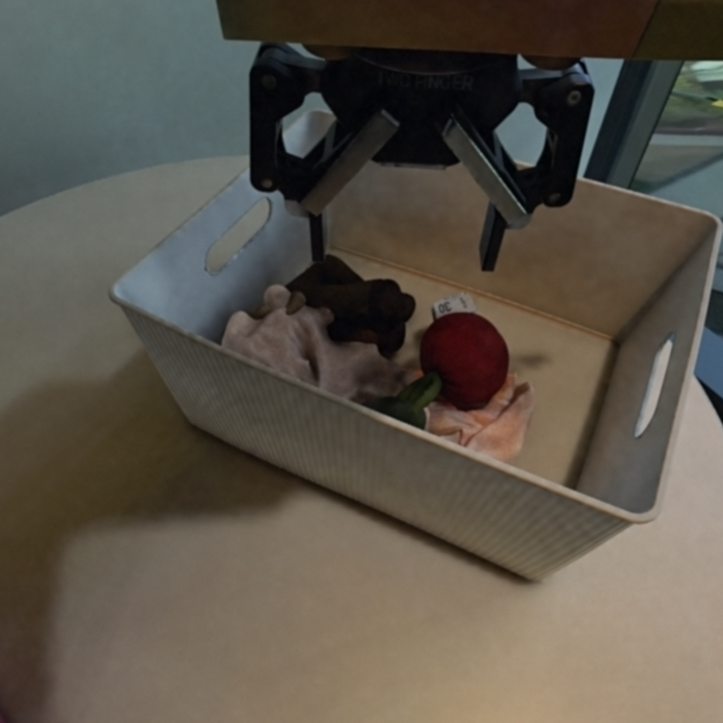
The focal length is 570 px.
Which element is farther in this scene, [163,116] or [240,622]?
[163,116]

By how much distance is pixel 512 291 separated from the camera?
1.962ft

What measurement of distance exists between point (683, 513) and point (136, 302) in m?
0.468

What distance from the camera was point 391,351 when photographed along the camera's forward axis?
549 mm

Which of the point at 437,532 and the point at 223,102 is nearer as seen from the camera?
the point at 437,532

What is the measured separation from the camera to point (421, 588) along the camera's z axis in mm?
433

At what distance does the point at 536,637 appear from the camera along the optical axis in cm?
41.1

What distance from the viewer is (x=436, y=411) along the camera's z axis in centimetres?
48.2

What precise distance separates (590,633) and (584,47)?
0.400 meters

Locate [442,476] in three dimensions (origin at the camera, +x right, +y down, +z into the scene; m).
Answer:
(0.053, 0.075, 0.369)

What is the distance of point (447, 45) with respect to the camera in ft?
0.488

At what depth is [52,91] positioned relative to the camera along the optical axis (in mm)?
870

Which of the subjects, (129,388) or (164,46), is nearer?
(129,388)

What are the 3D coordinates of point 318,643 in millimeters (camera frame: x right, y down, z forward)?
(-31, 205, 409)

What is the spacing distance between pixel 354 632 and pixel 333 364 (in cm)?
21.3

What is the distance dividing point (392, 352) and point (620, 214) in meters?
0.235

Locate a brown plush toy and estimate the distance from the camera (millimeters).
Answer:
(380,303), 502 millimeters

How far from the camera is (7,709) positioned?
1.261 feet
